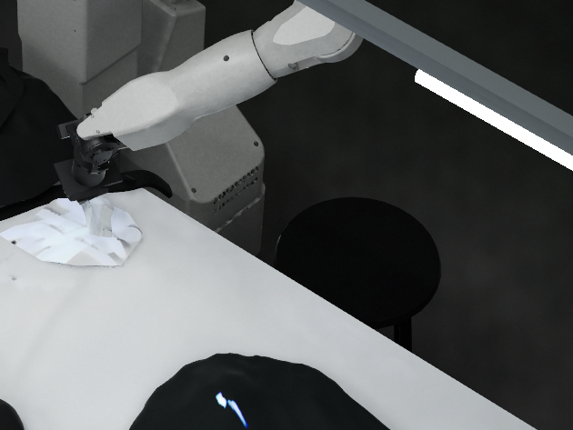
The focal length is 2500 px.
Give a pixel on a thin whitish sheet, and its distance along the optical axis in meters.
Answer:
(96, 224), 4.353 meters

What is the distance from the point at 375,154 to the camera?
5570 millimetres

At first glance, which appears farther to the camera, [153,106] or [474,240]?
[474,240]

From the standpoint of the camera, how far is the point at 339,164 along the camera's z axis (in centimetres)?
554.4

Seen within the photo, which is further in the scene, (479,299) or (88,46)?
(479,299)

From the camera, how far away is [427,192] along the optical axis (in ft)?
18.060

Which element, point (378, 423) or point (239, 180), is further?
point (239, 180)

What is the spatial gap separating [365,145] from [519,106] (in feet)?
8.281

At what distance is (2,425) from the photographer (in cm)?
397.6

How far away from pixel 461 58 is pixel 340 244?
65.73 inches

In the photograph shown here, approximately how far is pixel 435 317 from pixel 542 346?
0.763 ft

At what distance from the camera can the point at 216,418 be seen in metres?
4.050

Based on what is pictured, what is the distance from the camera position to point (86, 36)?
4568 mm

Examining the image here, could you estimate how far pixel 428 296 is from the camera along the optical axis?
15.389 ft

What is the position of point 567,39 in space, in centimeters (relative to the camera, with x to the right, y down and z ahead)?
(65.4, -40.9, 584.4)

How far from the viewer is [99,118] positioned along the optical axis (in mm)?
4113

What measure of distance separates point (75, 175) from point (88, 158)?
0.098 metres

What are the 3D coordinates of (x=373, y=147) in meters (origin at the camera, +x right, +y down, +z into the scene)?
(0.194, -0.150, 5.582)
